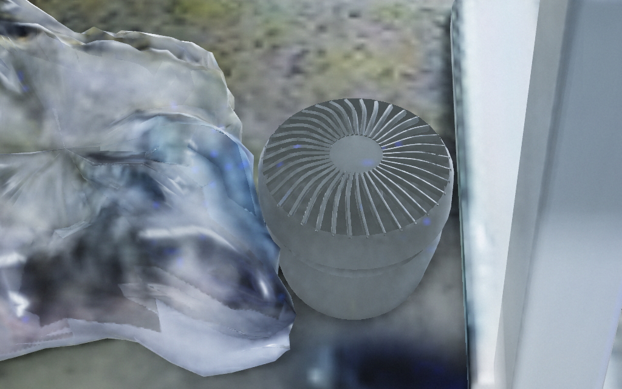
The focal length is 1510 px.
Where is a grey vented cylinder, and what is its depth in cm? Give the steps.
Location: (386, 165)
Opposite edges: (355, 98), (355, 319)
Apparent size = 319 − 98 = 221 px
Actual size ≈ 13.8 cm
Depth = focal length × actual size / apparent size = 1510 × 13.8 / 221 = 94.3 cm
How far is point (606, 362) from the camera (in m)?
0.71
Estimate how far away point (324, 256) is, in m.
0.84
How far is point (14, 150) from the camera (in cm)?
92.8
